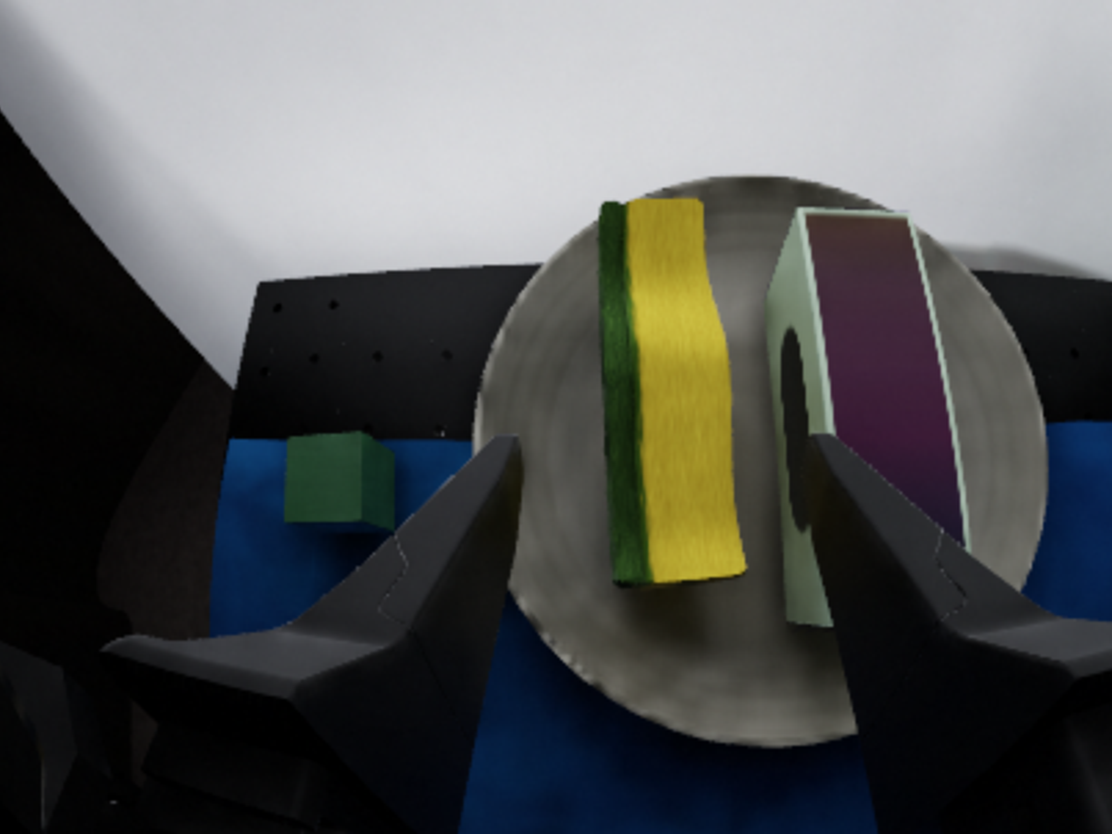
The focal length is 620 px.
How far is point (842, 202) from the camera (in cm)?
22.6
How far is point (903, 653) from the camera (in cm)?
7.5
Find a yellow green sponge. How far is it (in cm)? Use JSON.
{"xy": [660, 335], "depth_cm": 14.9}
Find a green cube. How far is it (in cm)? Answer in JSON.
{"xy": [324, 498], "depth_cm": 18.3}
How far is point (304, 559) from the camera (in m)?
0.21
